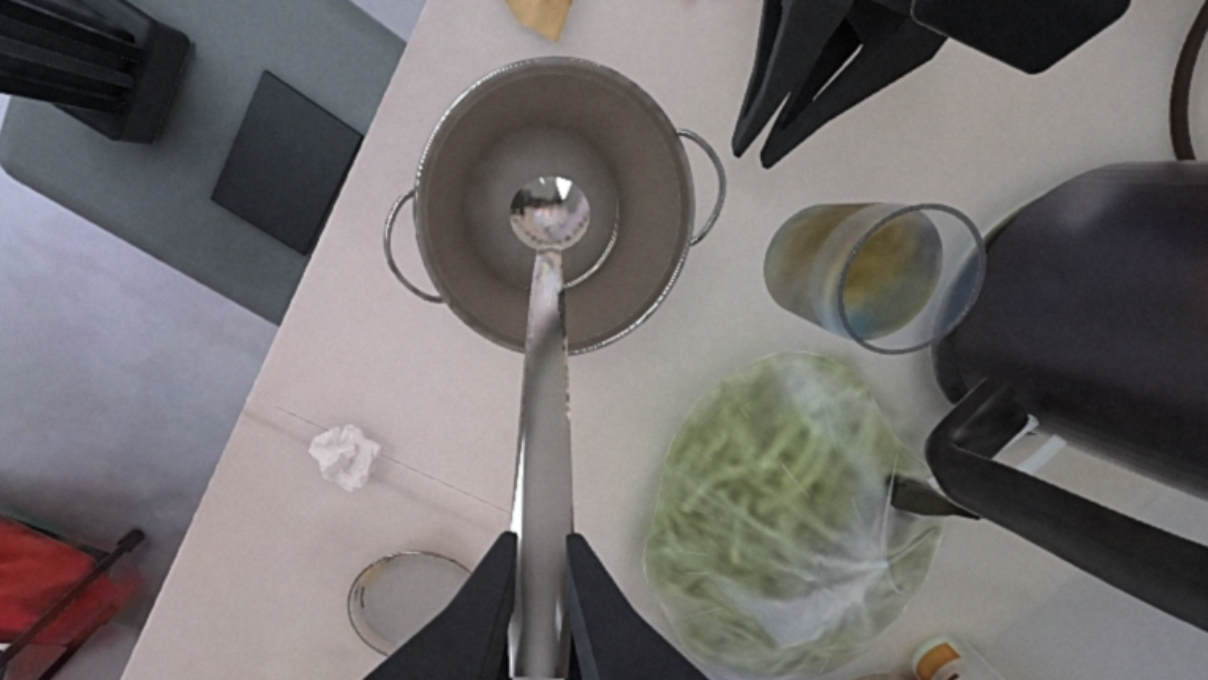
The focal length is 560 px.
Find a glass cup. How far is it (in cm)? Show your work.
Position in the image: (853, 279)
Edge pixels: (874, 202), (874, 352)
Size in pixels = 352 - 202 = 150 px
True size ~ 7.1 cm
Distance = focal length * true size / size in pixels = 560 * 7.1 / 150 = 26.5 cm
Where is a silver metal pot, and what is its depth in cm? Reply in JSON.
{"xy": [617, 280], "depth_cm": 31.1}
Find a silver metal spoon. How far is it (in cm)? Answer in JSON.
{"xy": [544, 432], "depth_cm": 11.8}
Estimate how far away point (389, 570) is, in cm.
40.1
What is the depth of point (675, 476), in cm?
36.7
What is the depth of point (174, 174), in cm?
81.0
